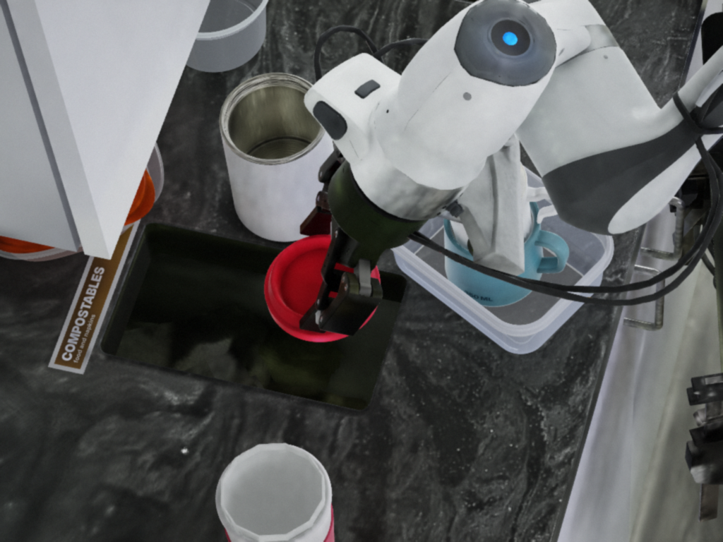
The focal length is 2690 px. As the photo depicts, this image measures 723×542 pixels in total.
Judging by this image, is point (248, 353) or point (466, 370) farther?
point (248, 353)

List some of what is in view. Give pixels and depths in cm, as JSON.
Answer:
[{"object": "white cabinet", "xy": [124, 87], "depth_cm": 179.5}, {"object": "clear container", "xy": [155, 190], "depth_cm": 236.2}]

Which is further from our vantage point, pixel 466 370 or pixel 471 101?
pixel 466 370

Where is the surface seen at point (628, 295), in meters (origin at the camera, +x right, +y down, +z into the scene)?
(0.251, 0.023, 2.530)

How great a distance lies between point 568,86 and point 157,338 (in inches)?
31.76

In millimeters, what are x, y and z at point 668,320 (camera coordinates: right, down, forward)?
(347, 55, 3038)

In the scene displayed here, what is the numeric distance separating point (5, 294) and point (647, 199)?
0.720 metres

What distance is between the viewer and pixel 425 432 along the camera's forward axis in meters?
2.273

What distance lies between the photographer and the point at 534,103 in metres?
1.843

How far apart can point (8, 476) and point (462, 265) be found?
0.423 m

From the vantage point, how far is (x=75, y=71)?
1690 mm

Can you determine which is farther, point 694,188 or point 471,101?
point 694,188

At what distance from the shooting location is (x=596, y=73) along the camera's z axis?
73.92 inches

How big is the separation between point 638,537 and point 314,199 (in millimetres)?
969

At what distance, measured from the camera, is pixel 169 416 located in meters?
2.298

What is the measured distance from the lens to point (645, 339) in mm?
2812

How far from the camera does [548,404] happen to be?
2.279 meters

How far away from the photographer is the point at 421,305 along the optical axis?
2.337 metres
